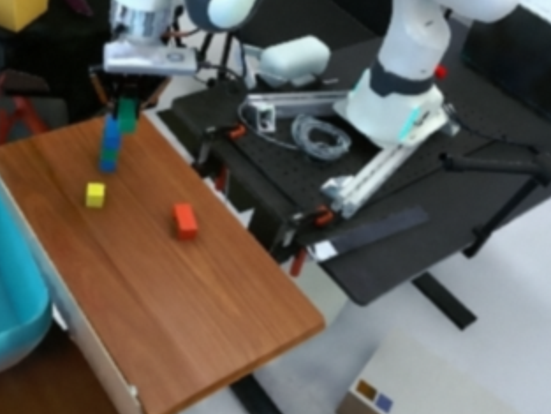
Q: At what distance from the camera does the laptop @ 536,44 appear?
A: about 1577 millimetres
Q: Does the surface at 196,245 lie farther from the camera than the carton @ 444,406? (Y/N)
A: N
Q: Need the closer of the surface at 396,11 and the surface at 199,393 to the camera.
A: the surface at 199,393
Q: Taking depth into account, what's the distance between the carton @ 444,406 and the laptop @ 536,44?
A: about 925 millimetres
